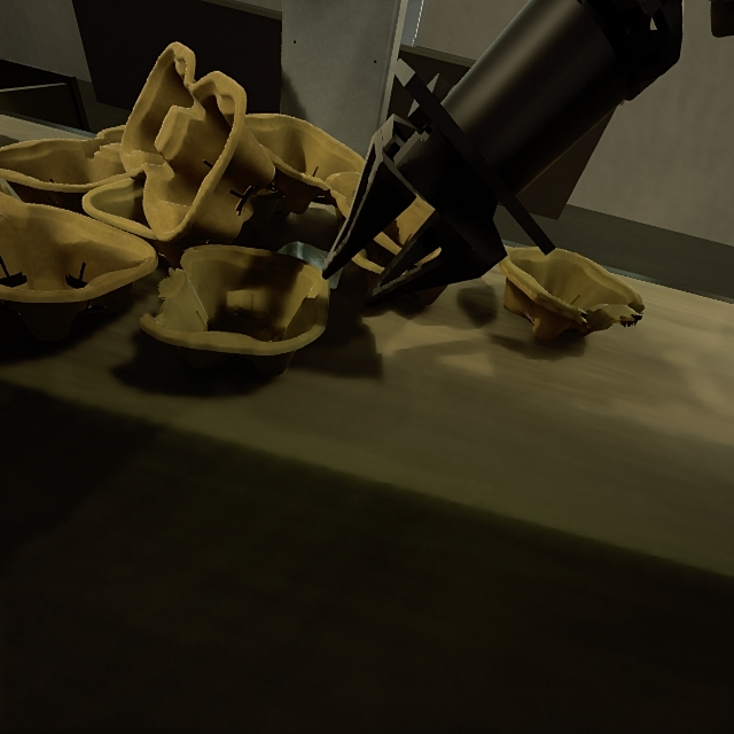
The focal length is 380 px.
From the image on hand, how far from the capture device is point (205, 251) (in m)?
0.259

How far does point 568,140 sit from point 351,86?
25.00 inches

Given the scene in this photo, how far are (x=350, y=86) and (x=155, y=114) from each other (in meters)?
0.435

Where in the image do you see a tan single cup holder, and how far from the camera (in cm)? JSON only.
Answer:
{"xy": [205, 288], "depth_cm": 26.7}

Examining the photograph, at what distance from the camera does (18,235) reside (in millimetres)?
245

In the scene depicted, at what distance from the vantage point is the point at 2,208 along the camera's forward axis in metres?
0.248

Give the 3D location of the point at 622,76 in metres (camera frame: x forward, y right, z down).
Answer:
(0.146, 0.098, -0.112)

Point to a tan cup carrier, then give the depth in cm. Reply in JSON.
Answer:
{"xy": [235, 165], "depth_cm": 23.6}

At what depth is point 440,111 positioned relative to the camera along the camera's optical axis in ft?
0.485

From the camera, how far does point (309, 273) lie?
268mm

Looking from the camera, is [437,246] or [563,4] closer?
[563,4]

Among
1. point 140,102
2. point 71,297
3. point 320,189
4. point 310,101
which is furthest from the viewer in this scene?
point 310,101

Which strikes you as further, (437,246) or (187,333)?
(437,246)

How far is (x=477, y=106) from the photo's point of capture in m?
0.158

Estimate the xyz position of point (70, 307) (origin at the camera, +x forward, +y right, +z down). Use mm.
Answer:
(210, -164, -33)

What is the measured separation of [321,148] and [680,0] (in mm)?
288

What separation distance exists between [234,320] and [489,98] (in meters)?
0.205

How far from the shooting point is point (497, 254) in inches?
7.49

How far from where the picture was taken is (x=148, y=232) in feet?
0.851
